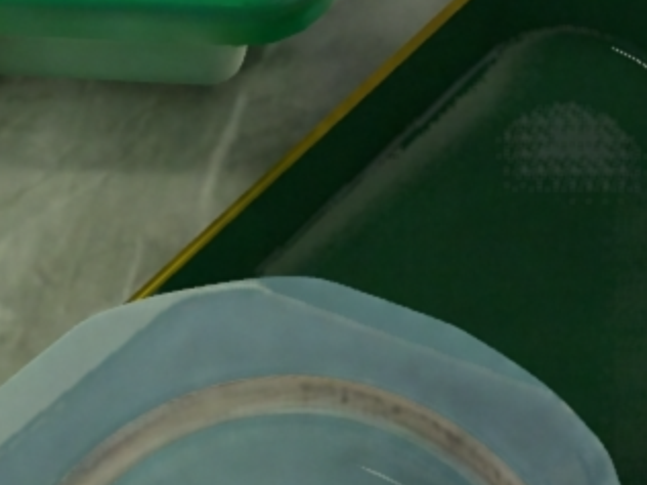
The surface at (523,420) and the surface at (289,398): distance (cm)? 1.9 cm
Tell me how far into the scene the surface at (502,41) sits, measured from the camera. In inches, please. 8.9 in
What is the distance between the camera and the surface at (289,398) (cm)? 9.1 cm
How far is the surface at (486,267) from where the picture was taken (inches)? 8.5 in
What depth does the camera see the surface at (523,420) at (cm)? 9.6 cm
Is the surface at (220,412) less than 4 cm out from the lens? no
